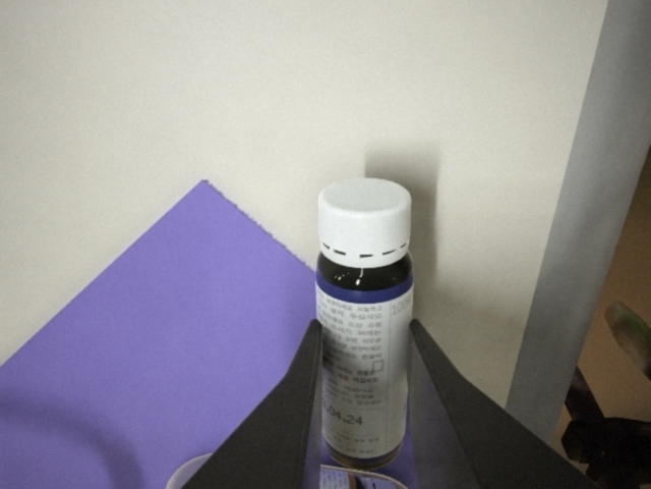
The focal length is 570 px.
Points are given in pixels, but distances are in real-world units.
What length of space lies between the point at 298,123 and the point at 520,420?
6.49 inches

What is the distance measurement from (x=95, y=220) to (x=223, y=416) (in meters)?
0.10

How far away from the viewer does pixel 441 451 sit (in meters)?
0.11

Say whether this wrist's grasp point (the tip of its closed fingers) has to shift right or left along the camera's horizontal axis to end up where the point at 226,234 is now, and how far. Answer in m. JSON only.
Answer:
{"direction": "left", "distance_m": 0.043}

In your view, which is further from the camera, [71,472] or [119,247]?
[71,472]

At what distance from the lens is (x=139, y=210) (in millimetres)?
178

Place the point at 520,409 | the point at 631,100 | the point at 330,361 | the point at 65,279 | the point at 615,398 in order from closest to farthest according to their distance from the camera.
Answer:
the point at 330,361 → the point at 631,100 → the point at 65,279 → the point at 520,409 → the point at 615,398

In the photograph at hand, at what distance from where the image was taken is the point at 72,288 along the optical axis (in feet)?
0.64

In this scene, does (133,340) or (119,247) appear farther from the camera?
(133,340)

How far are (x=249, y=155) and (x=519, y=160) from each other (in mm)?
80

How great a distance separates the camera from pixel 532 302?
0.20 meters

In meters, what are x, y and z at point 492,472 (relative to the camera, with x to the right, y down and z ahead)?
(0.026, 0.035, 0.089)

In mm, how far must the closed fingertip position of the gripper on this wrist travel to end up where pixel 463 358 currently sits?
85

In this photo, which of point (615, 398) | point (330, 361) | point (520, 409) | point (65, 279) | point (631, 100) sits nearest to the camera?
point (330, 361)

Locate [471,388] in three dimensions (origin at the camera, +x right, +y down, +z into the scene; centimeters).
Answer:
(2.9, 2.8, 11.2)

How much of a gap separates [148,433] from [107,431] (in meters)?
0.02

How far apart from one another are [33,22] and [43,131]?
30 mm

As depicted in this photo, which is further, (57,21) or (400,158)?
(400,158)

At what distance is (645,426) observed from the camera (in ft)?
1.10

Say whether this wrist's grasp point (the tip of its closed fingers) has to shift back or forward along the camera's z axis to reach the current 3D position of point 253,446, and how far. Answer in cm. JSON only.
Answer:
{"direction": "back", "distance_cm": 5.1}

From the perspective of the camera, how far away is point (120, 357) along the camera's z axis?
0.21 m

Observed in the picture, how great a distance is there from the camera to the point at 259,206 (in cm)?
17.8

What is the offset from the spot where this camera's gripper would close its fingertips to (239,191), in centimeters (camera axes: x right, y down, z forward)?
(-3.7, -4.1, 2.9)

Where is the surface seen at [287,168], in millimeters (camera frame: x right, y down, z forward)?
(-11, -23, 171)

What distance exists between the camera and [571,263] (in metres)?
0.20

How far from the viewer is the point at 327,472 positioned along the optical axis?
9.48 inches
